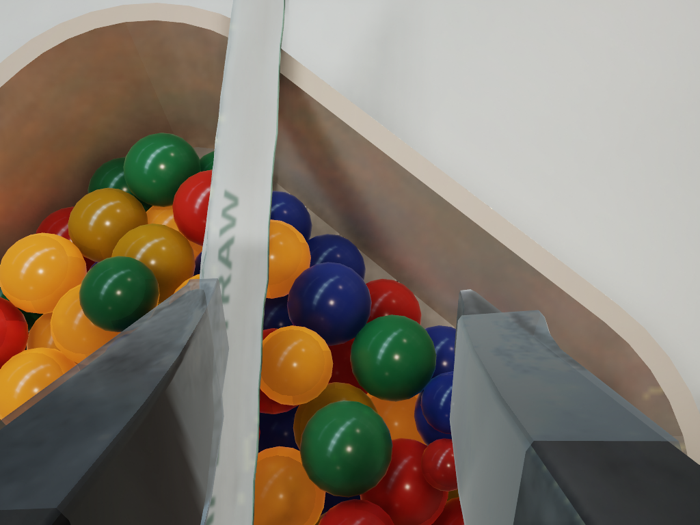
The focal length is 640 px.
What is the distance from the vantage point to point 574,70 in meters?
0.194

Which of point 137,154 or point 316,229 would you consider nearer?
point 137,154

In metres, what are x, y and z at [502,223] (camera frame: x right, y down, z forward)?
(0.030, -0.008, 0.127)

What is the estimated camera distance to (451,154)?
0.608ft

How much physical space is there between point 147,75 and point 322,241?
58 mm

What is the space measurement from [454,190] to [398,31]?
0.089 meters

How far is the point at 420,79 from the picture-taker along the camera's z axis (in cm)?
19.2

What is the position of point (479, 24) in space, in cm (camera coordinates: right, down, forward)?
(4.0, -7.4, 19.8)

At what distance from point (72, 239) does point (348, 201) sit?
2.63 inches

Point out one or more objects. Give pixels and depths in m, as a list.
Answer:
- orange bead (292, 355): 0.122 m
- green ball (330, 461): 0.116 m

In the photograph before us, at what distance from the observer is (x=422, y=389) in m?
0.137

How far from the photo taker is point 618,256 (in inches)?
6.97

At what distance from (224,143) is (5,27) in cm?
12.2

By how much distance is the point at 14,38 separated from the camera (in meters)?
0.195

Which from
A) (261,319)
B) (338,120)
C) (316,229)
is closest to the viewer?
(261,319)

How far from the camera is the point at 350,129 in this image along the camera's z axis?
134 mm

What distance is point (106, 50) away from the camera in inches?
5.71

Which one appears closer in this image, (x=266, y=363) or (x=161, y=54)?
(x=266, y=363)
